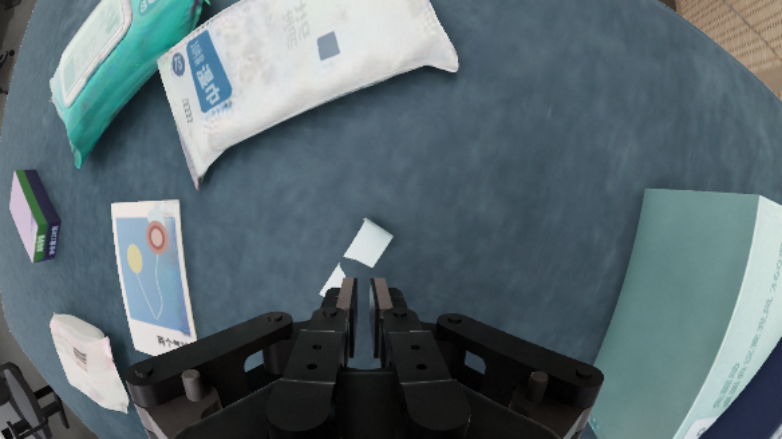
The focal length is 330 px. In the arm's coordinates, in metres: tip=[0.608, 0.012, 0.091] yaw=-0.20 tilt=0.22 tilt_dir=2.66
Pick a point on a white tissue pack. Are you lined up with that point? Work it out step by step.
White tissue pack: pixel (97, 379)
Where the gripper would land: (381, 271)
Gap right in the image: about -0.294 m
Gap up in the image: about -0.150 m
Image right, in the arm's axes = (cos(yaw), sin(yaw)) = (cos(-0.20), sin(-0.20)) = (0.980, -0.199)
Image up, in the arm's axes = (-sin(yaw), cos(yaw)) = (0.199, 0.980)
Move = gap right * image right + gap up * image up = -0.294 * (0.980, -0.199) + (-0.150) * (0.199, 0.980) = (-0.318, -0.088) m
New position = tip + move = (0.608, 0.012) + (-0.318, -0.088) = (0.290, -0.076) m
Length of the move = sqrt((-0.318)^2 + (-0.088)^2) = 0.330 m
Lined up (within 0.02 m)? 0.330 >= 0.02, so no
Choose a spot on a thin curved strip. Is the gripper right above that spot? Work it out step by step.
Thin curved strip: pixel (371, 234)
Where the gripper would land: (381, 271)
Gap right in the image: about -0.007 m
Gap up in the image: about 0.022 m
Image right, in the arm's axes = (cos(yaw), sin(yaw)) = (cos(-0.20), sin(-0.20)) = (0.980, -0.199)
Image up, in the arm's axes = (-sin(yaw), cos(yaw)) = (0.199, 0.980)
Move = gap right * image right + gap up * image up = -0.007 * (0.980, -0.199) + 0.022 * (0.199, 0.980) = (-0.002, 0.023) m
New position = tip + move = (0.608, 0.012) + (-0.002, 0.023) = (0.606, 0.035) m
Length of the move = sqrt((-0.002)^2 + 0.023^2) = 0.023 m
Lined up (within 0.02 m)? 0.023 >= 0.02, so no
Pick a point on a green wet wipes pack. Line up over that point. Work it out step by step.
Green wet wipes pack: pixel (130, 46)
Where the gripper would land: (381, 271)
Gap right in the image: about -0.169 m
Gap up in the image: about 0.150 m
Image right, in the arm's axes = (cos(yaw), sin(yaw)) = (cos(-0.20), sin(-0.20)) = (0.980, -0.199)
Image up, in the arm's axes = (-sin(yaw), cos(yaw)) = (0.199, 0.980)
Move = gap right * image right + gap up * image up = -0.169 * (0.980, -0.199) + 0.150 * (0.199, 0.980) = (-0.136, 0.181) m
New position = tip + move = (0.608, 0.012) + (-0.136, 0.181) = (0.472, 0.193) m
Length of the move = sqrt((-0.136)^2 + 0.181^2) = 0.226 m
Lined up to begin with (within 0.02 m)? 0.226 >= 0.02, so no
